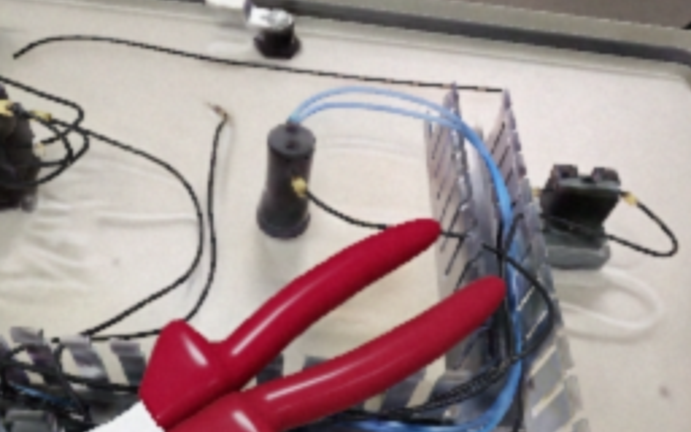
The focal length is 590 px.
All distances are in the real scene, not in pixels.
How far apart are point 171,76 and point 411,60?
0.478 feet

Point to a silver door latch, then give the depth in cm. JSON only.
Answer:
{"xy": [244, 4], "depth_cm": 35.2}

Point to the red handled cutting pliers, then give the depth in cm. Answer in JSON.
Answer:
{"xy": [219, 419], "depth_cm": 14.5}

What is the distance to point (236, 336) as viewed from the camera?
16.6cm

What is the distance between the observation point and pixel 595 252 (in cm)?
27.4

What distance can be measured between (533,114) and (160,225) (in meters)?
0.22

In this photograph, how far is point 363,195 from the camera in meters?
0.30

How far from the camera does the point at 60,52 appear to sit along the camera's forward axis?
34.2 cm

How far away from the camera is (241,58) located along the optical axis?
359mm

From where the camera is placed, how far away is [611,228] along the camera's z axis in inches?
11.98

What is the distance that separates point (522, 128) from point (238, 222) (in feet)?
0.58

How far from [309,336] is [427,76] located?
19.7cm

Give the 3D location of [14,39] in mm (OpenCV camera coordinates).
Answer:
(-191, -99, 344)

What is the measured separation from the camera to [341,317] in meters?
0.25

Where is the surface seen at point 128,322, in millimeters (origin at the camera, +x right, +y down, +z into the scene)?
(-89, 44, 234)

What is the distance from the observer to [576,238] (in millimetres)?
270
